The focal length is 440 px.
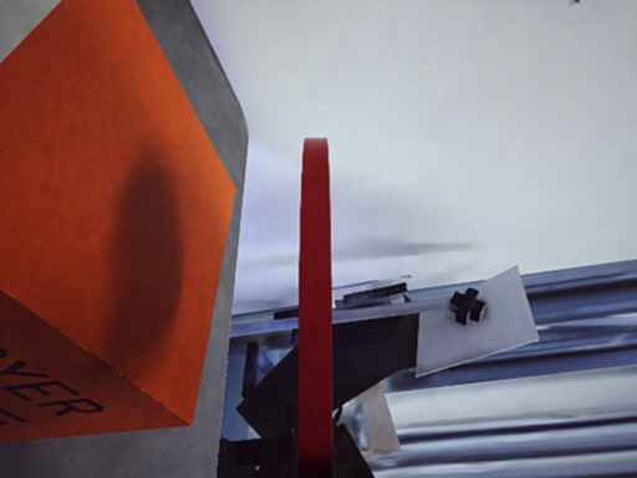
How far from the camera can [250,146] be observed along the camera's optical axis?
71.8 centimetres

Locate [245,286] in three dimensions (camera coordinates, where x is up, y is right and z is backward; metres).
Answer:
(-0.120, -0.182, -1.099)

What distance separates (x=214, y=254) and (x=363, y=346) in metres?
1.142

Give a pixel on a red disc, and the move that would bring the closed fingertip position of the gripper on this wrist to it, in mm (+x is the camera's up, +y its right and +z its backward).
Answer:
(320, 459), offset (4, 1, 14)

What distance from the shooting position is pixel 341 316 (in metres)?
0.915

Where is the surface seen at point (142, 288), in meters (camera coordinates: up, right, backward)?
(-0.018, -0.063, -0.158)

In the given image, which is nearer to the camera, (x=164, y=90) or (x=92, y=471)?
(x=164, y=90)

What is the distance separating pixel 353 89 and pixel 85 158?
0.544m

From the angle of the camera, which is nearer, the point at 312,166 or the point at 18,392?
the point at 312,166

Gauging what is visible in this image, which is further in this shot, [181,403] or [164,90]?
[164,90]

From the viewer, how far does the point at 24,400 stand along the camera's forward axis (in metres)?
0.156

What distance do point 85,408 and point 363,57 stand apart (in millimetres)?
550

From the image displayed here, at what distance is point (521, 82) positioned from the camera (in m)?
0.632

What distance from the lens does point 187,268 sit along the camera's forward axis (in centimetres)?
19.2

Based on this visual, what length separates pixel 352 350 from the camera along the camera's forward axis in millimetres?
1308

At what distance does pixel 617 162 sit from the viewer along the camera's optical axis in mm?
770

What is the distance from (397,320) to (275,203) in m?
0.536

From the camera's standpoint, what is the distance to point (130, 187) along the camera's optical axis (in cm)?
16.1
